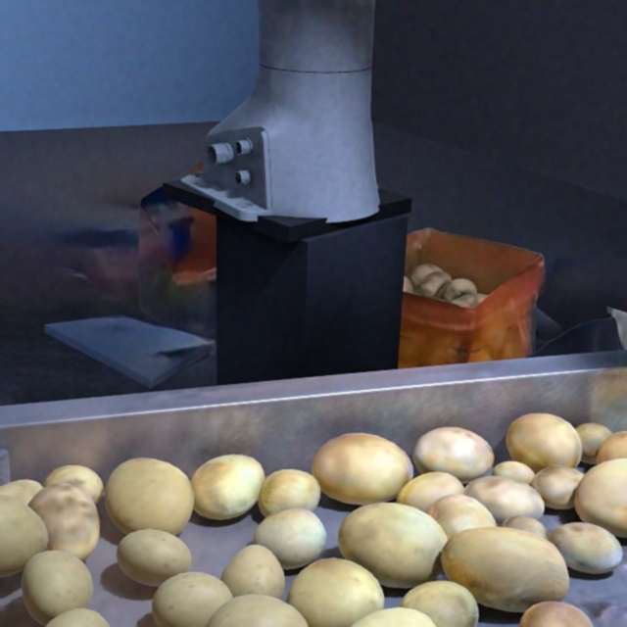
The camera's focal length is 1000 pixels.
[request] which is deeper the surface at (393, 319) or the surface at (190, 482)
Answer in a sentence.
[reply] That's the surface at (393, 319).
[request] Say how much deeper the surface at (360, 29) sits than the surface at (146, 612). Tell me briefly.
[reply] by 492 mm
[request] Estimate how far the surface at (393, 319) lies from the potato at pixel (582, 548) in the physical scene. Tell me briefly.
[reply] approx 611 mm
[request] Estimate depth: the potato at pixel (582, 548). Tell me briefly.
[reply] 461 mm or so.
[request] Give me the range from the camera to the surface at (246, 366). Tell me briefly.
[reply] Somewhere near 1059 mm.
[request] If I'm looking through this camera, how far away is the surface at (542, 529)? Tell me briefly.
[reply] Somewhere near 477 mm.
